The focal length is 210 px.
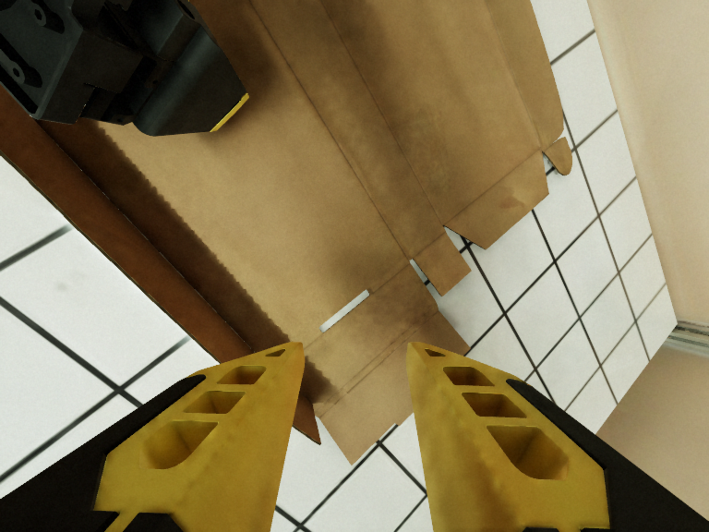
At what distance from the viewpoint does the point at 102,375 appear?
0.485ft

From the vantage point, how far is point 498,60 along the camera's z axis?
219mm

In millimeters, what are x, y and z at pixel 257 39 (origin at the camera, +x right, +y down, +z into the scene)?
(-71, -164, 156)

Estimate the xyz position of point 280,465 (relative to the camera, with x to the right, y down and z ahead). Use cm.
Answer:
(-2.4, 6.4, 6.9)

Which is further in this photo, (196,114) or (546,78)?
(546,78)

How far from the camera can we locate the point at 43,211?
0.133 m

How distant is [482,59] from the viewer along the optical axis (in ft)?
0.701

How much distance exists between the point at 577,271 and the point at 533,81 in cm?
23.8

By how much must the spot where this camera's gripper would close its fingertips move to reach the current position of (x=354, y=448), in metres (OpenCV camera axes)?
(0.001, 0.120, 0.092)

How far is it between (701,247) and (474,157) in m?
0.440

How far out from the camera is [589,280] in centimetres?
29.8

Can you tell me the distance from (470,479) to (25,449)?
10.50 inches

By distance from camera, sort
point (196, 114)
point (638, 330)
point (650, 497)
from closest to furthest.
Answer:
point (650, 497) < point (196, 114) < point (638, 330)

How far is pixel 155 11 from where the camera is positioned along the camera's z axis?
0.081m

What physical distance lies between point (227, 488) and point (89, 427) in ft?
0.662

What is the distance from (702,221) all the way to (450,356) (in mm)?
547

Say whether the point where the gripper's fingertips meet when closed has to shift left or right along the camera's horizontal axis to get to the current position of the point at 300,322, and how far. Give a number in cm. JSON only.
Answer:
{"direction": "left", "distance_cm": 4.6}

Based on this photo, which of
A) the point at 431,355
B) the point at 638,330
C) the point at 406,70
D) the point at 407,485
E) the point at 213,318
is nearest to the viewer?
the point at 431,355

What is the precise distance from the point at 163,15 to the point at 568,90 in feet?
1.265

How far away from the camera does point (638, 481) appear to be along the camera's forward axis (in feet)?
0.110

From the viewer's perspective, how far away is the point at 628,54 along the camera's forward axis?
0.278 meters

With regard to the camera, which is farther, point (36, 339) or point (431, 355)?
point (36, 339)

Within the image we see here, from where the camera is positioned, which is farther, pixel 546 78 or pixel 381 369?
pixel 546 78

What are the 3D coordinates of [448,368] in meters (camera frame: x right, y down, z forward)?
(0.030, 0.033, 0.069)

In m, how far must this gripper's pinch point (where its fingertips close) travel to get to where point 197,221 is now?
0.146

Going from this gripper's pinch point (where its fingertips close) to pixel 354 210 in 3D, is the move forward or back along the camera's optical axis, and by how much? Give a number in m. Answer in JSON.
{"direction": "forward", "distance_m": 0.095}

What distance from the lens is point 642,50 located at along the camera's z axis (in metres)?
0.269
